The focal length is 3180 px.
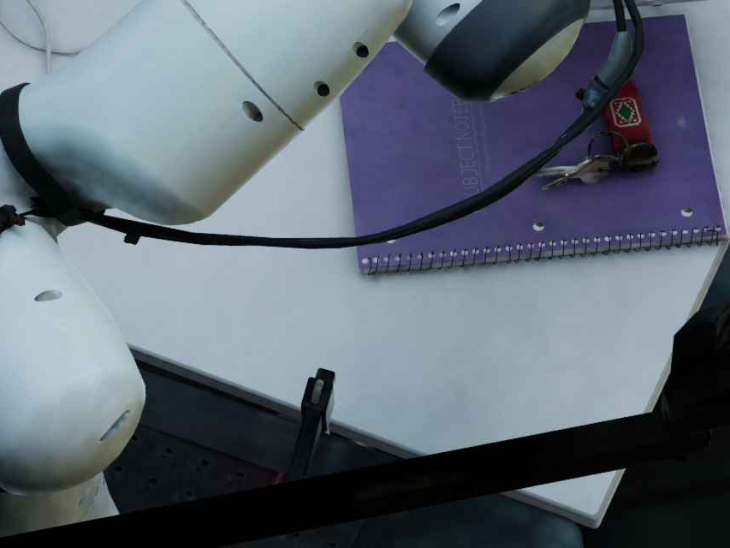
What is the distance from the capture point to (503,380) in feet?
7.38

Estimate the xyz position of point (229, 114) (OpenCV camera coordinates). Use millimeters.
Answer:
(-71, -84, 1666)

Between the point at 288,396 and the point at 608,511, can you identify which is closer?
the point at 288,396

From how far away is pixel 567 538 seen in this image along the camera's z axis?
205.8 centimetres

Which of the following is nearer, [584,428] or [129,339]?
[584,428]

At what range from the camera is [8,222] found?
168.7 centimetres

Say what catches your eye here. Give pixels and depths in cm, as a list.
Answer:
- white cable [16,37]: 243.0 cm
- small red key fob [625,111]: 235.1 cm

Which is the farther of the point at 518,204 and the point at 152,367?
the point at 152,367

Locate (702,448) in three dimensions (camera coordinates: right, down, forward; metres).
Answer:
(0.183, 0.094, 1.723)

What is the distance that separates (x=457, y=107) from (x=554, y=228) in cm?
13.1

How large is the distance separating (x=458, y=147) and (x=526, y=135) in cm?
5.2

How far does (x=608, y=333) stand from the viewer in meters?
2.27

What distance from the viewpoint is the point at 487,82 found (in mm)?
1750

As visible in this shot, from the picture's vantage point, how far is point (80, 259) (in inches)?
91.31

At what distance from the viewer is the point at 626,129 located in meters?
2.34

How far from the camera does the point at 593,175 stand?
2.33 m

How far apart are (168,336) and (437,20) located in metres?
0.60

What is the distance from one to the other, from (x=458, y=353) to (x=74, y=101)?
645 mm
